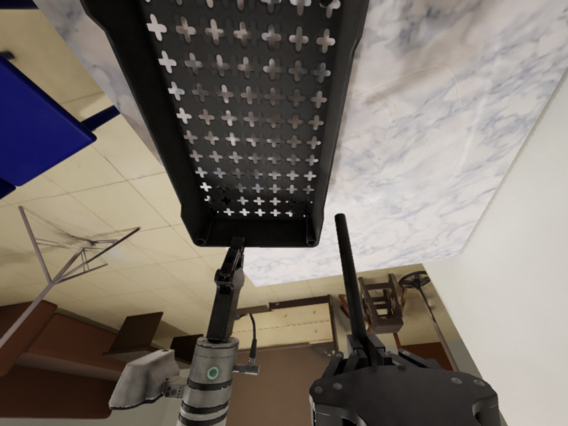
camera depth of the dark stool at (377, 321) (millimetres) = 1768
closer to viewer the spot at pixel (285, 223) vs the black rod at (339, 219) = black rod at (339, 219)
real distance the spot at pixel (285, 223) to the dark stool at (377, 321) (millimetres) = 1873
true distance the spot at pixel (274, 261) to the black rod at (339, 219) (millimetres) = 395
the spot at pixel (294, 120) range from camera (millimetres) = 313
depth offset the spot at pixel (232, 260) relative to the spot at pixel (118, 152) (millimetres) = -842
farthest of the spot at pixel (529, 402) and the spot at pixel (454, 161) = spot at pixel (529, 402)
